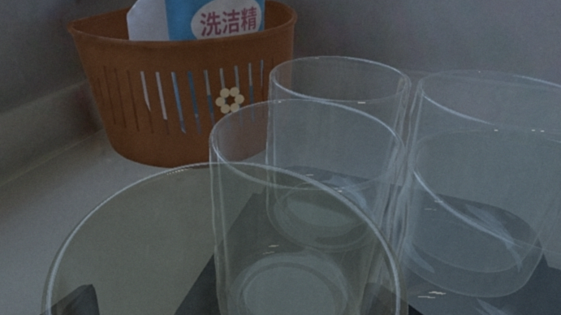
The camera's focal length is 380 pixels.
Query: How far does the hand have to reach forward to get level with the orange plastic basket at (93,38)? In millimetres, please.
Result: I'd say 200 millimetres.
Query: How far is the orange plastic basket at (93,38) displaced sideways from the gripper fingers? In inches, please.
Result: About 4 inches to the left, I think.
